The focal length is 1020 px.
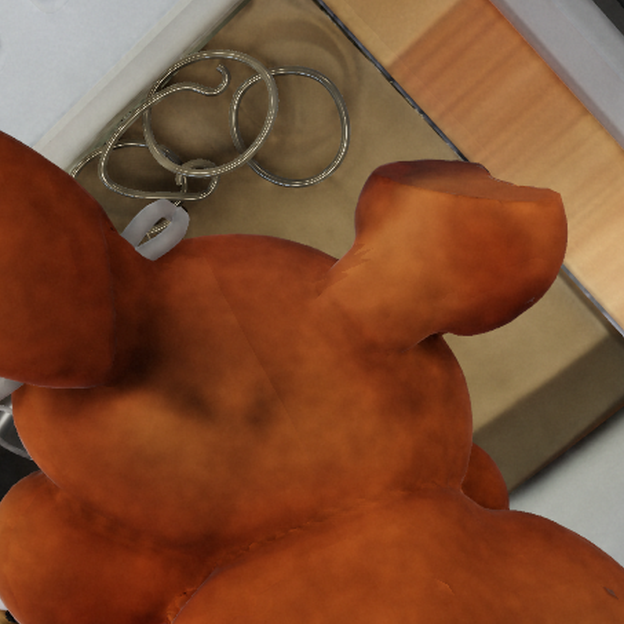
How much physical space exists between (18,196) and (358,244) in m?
0.030

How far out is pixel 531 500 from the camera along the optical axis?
0.915 ft

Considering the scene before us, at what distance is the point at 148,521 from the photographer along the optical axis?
0.082m

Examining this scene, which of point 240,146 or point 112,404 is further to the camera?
point 240,146

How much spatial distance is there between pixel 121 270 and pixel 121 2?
0.375 feet

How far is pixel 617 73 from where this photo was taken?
165mm

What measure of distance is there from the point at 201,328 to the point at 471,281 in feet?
0.073

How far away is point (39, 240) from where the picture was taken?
0.073 metres

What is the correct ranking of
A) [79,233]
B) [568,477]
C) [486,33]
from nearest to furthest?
[79,233], [486,33], [568,477]

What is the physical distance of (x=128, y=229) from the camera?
8.5cm

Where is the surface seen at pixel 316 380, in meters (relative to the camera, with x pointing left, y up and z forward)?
(0.000, -0.006, 0.085)

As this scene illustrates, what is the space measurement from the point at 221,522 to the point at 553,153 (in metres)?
0.122

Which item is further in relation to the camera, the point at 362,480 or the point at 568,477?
the point at 568,477

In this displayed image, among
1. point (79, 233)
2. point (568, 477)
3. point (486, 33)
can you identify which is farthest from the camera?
point (568, 477)

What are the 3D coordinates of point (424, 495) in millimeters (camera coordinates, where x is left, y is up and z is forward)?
(-9, -15, 88)

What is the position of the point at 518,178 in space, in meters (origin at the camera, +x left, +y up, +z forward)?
(-0.037, 0.024, 0.185)

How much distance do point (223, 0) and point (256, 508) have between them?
193mm

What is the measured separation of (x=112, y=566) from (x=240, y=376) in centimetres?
1.8

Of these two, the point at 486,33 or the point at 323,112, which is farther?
the point at 323,112

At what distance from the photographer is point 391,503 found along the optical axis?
86 mm

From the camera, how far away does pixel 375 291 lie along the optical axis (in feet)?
0.282

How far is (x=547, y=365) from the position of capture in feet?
0.910

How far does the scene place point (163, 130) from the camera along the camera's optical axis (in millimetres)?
282
